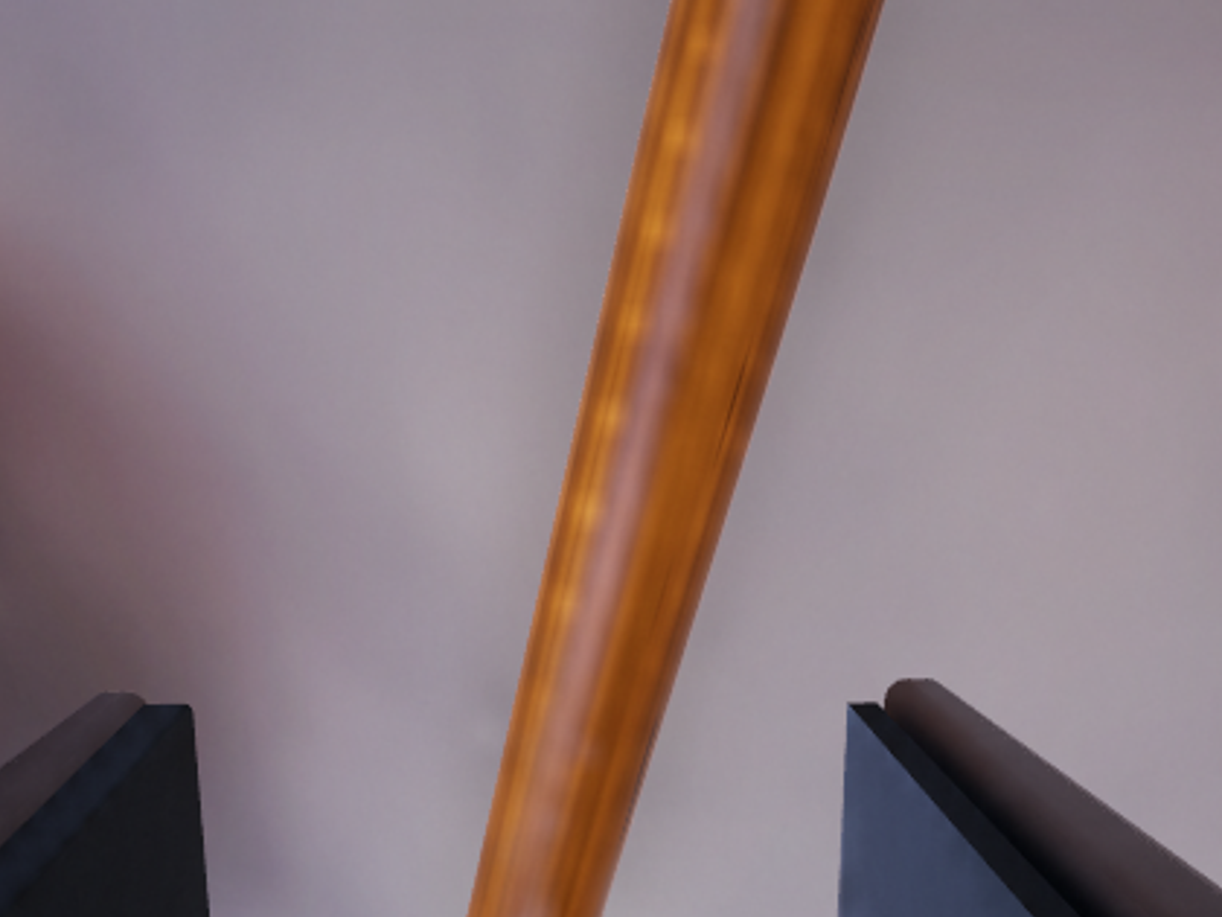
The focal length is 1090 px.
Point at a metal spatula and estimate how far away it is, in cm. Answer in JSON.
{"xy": [676, 455], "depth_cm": 12.2}
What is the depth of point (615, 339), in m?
0.121
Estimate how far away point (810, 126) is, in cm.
10.8
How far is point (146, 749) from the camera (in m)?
0.064
